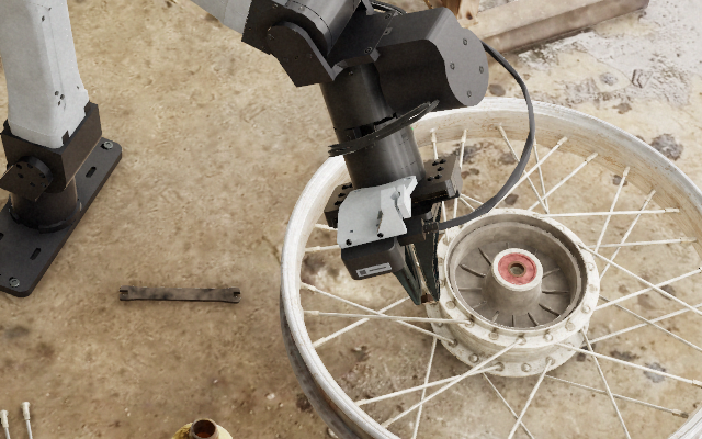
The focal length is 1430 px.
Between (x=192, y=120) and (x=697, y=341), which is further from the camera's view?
(x=192, y=120)

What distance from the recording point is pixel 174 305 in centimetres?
134.8

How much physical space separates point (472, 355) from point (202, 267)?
278 mm

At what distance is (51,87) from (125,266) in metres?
0.229

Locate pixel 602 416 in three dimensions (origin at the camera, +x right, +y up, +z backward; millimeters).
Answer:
(228, -178, -1292)

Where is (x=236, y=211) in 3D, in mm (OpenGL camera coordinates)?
(-114, 8, -1418)

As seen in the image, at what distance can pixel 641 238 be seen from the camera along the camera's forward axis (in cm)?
142.0

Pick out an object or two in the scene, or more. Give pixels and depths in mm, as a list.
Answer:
- grey spoke wrench (224, 293): 1354 mm

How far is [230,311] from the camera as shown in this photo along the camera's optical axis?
4.422 feet

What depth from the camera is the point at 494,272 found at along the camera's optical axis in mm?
1272

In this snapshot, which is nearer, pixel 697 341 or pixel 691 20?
pixel 697 341

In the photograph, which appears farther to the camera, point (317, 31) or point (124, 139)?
point (124, 139)

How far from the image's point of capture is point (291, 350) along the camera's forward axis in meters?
1.274

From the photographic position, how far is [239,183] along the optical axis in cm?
143.9

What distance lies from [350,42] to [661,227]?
0.518 metres

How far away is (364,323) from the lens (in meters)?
1.340

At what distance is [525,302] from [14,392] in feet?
1.526

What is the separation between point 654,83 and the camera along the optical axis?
155.2 cm
